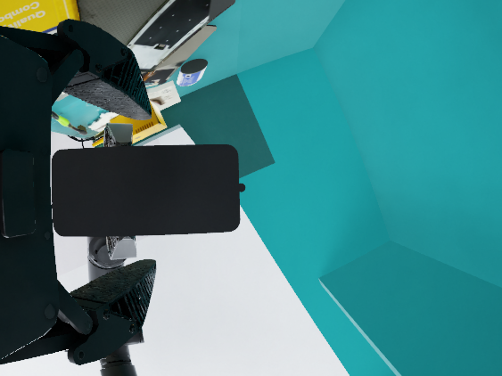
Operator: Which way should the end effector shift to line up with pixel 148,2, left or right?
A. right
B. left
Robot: B
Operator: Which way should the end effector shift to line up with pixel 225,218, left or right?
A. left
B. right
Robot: B
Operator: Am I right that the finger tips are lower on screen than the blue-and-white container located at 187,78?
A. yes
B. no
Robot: A
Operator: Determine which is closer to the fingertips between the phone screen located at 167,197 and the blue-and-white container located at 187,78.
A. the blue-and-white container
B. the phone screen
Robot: B
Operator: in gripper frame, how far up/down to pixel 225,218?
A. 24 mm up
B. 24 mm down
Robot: B
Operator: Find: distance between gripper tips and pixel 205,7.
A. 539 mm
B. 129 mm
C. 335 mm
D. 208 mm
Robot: D
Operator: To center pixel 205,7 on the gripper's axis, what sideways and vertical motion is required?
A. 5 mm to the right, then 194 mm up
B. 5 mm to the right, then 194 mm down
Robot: A
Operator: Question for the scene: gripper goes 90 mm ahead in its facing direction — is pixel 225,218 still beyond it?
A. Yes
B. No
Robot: B
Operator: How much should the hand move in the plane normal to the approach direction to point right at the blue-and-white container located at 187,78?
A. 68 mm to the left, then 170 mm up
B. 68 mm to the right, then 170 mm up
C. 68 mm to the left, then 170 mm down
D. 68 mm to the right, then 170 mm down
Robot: A
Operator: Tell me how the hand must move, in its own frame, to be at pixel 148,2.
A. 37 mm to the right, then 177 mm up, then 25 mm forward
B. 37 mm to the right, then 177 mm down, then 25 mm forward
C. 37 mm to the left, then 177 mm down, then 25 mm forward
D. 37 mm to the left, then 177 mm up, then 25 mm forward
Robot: D
